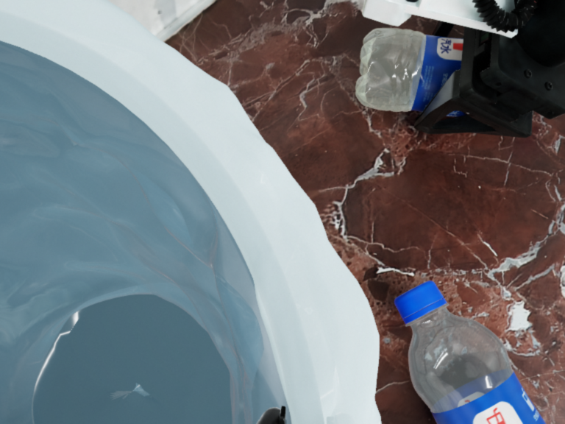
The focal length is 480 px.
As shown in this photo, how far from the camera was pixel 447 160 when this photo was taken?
0.382 meters

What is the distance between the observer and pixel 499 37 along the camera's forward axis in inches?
11.04

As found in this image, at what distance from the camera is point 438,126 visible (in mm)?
365

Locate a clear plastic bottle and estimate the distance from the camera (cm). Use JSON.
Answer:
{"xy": [446, 350], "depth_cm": 28.8}

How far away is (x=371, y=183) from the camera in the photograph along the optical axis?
38.1cm

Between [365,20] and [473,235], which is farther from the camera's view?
[365,20]

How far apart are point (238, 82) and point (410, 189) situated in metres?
0.171

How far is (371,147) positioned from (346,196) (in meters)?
0.046

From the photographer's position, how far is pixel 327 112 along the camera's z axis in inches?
15.86

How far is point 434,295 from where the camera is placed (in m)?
0.309

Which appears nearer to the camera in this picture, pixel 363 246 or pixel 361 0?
pixel 363 246

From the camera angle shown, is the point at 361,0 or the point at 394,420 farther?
the point at 361,0

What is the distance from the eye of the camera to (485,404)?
274 mm

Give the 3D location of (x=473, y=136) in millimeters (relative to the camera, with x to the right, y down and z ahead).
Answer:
(153, -60, 387)

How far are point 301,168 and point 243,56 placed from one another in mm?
119

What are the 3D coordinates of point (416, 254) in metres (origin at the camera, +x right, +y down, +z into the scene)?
(0.100, 0.032, 0.362)

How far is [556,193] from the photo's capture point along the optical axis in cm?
36.8

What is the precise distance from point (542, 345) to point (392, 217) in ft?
0.444
